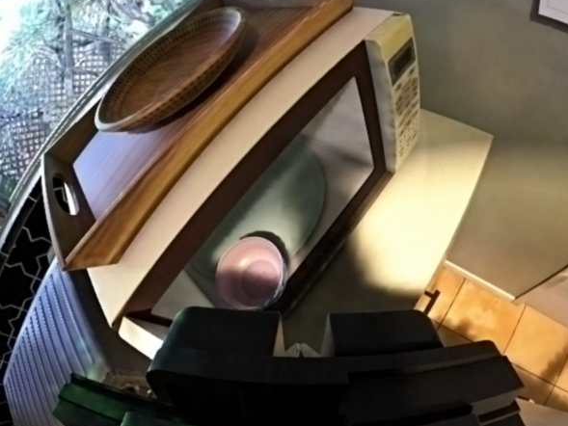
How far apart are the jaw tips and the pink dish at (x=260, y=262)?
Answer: The separation between the fingertips and the pink dish at (x=260, y=262) measures 31.9 cm.
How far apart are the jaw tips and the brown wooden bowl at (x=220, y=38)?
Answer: The separation between the fingertips and the brown wooden bowl at (x=220, y=38) measures 41.2 cm.
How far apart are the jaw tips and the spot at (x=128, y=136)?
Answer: The separation between the fingertips and the spot at (x=128, y=136) measures 37.8 cm.
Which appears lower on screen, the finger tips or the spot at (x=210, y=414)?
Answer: In the 2D image, the spot at (x=210, y=414) appears lower than the finger tips.
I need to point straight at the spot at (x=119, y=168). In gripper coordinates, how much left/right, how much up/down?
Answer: The in-plane displacement from the gripper axis to the spot at (x=119, y=168) amounts to 24.2 cm left and 5.5 cm up.
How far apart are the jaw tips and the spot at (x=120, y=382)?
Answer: The separation between the fingertips and the spot at (x=120, y=382) measures 28.7 cm.
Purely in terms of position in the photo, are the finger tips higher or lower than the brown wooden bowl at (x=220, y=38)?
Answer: The finger tips are lower in the photo.
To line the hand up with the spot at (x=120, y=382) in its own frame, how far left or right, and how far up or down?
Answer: In the gripper's own frame, pointing the fingers straight at the spot at (x=120, y=382) calls for a shift of 22.7 cm left and 16.8 cm down.
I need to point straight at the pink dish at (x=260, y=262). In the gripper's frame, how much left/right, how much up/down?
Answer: Aligning the claw with the pink dish at (x=260, y=262) in the gripper frame takes 6.8 cm left and 12.8 cm down.
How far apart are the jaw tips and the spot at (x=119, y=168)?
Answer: The separation between the fingertips and the spot at (x=119, y=168) measures 32.9 cm.
